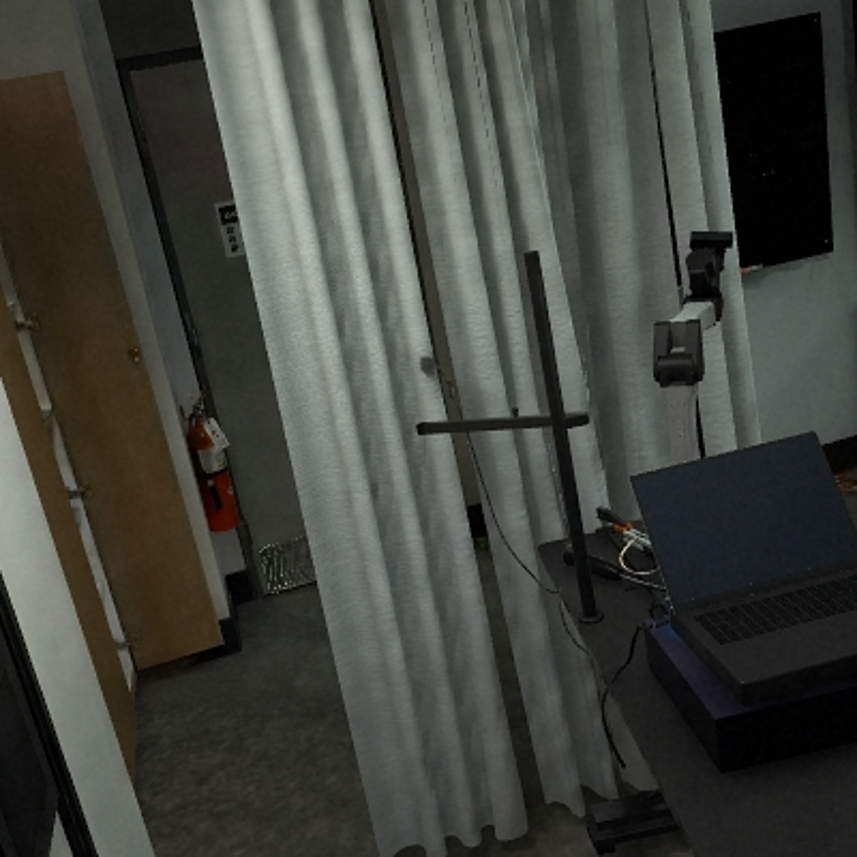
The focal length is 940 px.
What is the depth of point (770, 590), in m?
1.530
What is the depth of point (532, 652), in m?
2.315
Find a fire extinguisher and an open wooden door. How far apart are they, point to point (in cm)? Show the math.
Fire extinguisher: pixel (204, 444), depth ≈ 350.8 cm
Open wooden door: pixel (73, 341), depth ≈ 306.6 cm
Offset in the image plane ≈ 48.0 cm
Depth offset = 350.8 - 306.6 = 44.2 cm
Straight-line distance = √(offset in the image plane² + depth offset²) = √(48.0² + 44.2²) = 65.3 cm
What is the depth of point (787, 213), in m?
3.684
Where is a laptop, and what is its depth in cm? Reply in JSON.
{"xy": [802, 588], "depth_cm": 151.6}
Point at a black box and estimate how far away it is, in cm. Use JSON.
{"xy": [716, 727], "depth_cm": 131.5}
